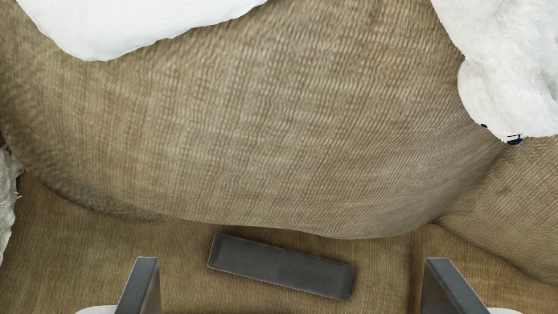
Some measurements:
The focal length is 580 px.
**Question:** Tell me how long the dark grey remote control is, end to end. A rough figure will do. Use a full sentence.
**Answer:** The longest measurement of the dark grey remote control is around 18 cm.

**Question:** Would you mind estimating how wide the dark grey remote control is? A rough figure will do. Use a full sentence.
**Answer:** The dark grey remote control is roughly 4 cm across.

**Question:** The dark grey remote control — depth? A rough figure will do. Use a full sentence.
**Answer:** Seen from the camera, the dark grey remote control lies at a depth of 71 cm.

